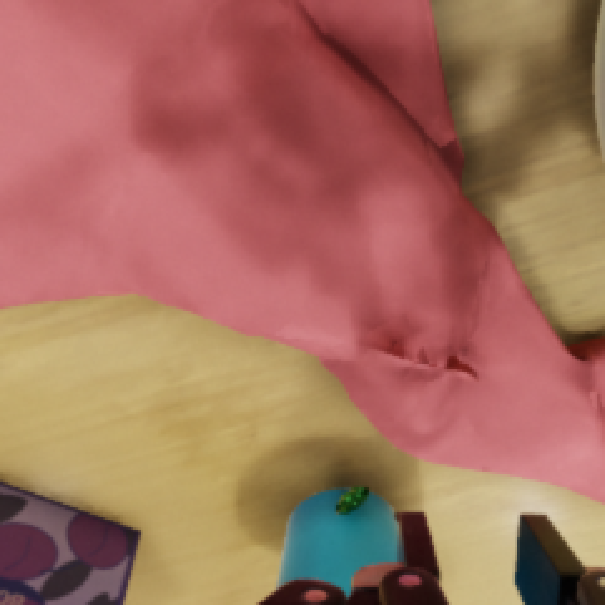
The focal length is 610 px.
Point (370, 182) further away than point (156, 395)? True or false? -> False.
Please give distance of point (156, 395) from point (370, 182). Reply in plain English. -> 5.6 inches
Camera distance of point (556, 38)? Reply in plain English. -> The camera is 8.2 inches from point (556, 38).
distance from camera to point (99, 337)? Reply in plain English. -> About 10.5 inches from the camera.
